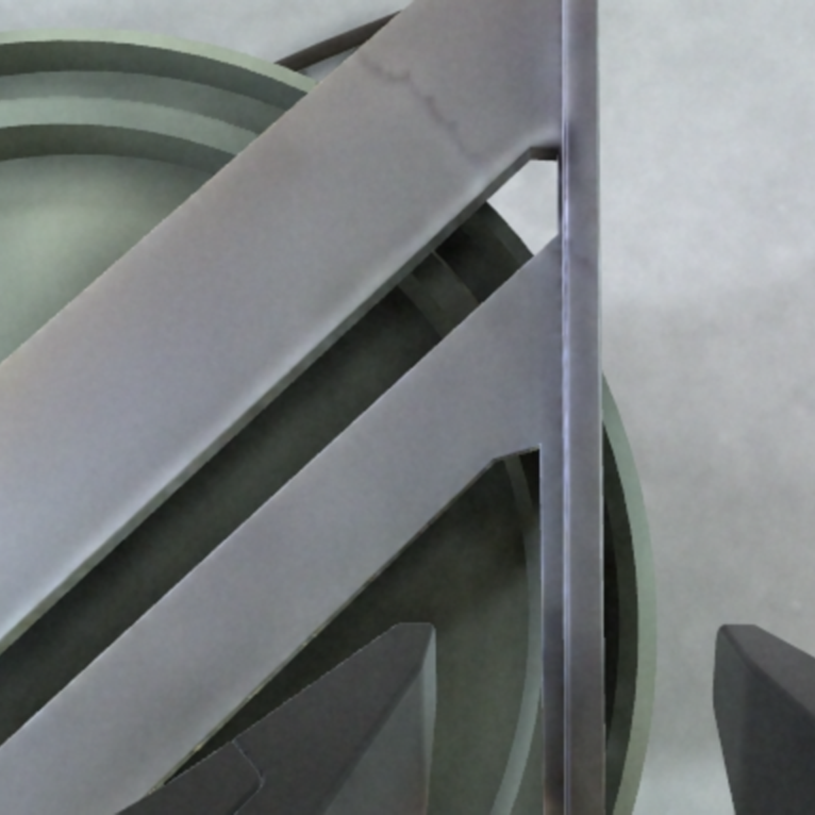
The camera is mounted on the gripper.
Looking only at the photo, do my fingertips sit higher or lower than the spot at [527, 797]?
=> In the photo, the fingertips appear higher than the spot at [527, 797].
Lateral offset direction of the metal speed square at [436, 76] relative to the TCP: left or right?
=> I'm going with left.
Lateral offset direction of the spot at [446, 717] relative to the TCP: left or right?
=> I'm going with left.
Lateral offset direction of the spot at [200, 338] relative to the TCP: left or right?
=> I'm going with left.
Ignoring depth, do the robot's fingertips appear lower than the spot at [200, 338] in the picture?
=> Yes.
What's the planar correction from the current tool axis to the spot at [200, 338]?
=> It's 4.6 cm to the left and 3.4 cm up.
